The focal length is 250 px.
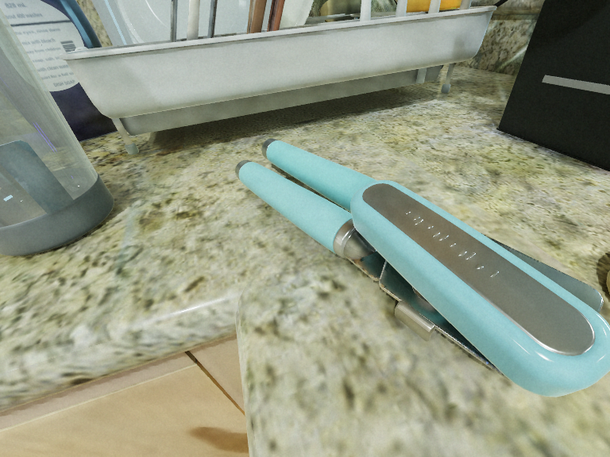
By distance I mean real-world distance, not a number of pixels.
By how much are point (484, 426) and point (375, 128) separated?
0.266 metres

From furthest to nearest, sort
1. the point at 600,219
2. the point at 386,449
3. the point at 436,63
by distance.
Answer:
the point at 436,63, the point at 600,219, the point at 386,449

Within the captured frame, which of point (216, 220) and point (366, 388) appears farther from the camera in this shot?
point (216, 220)

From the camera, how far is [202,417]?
28.1cm

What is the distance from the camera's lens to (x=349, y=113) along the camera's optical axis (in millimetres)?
327

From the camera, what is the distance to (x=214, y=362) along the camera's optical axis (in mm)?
214

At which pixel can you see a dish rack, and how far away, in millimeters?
(403,52), 254 millimeters

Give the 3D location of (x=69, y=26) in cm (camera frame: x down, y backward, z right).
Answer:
(-21.6, -26.6, -25.2)

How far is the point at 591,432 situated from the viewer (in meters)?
0.078

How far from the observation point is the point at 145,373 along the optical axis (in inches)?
7.59

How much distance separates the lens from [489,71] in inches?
17.29

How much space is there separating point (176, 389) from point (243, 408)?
0.374 ft

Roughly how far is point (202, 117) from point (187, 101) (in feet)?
0.212

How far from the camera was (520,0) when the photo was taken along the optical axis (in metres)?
0.361

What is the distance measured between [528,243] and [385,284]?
9.4cm

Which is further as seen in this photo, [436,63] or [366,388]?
[436,63]

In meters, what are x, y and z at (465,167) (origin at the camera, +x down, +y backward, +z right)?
(-0.050, -0.203, 0.131)

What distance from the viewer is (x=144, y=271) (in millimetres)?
143
